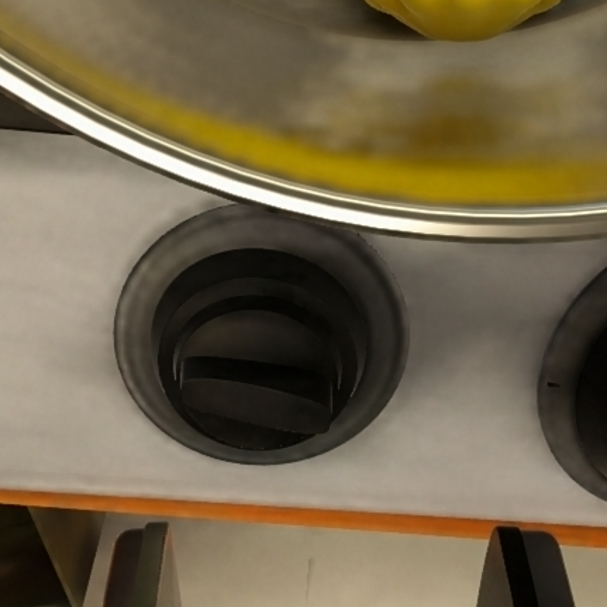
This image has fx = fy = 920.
Operator: am i right that the spot at <3, 216> is further from camera than the spot at <465, 485>
Reply YES or NO.
Robot: NO.
Operator: Find the distance between the spot at <109, 288> and the spot at <83, 47>. Report lengths in centimetres.
Robot: Roughly 9.1 centimetres.
Operator: what depth is the spot at <428, 441> at
Report lengths in centimetres.
Robot: Roughly 16.9 centimetres.
Operator: Estimate the distance between the camera and the spot at <83, 47>. Report lengths in centimetres.
Robot: Roughly 6.6 centimetres.
